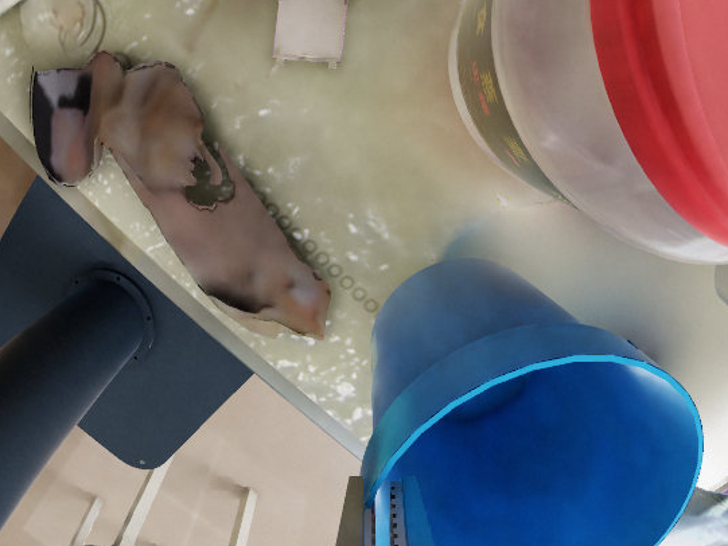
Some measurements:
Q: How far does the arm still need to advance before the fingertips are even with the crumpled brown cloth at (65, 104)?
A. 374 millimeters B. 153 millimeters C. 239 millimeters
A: B.
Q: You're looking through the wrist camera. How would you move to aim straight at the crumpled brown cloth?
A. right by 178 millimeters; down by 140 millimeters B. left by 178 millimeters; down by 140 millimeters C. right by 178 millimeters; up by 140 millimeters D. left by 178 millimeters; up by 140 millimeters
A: D.
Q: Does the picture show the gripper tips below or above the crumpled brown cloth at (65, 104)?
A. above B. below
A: B.
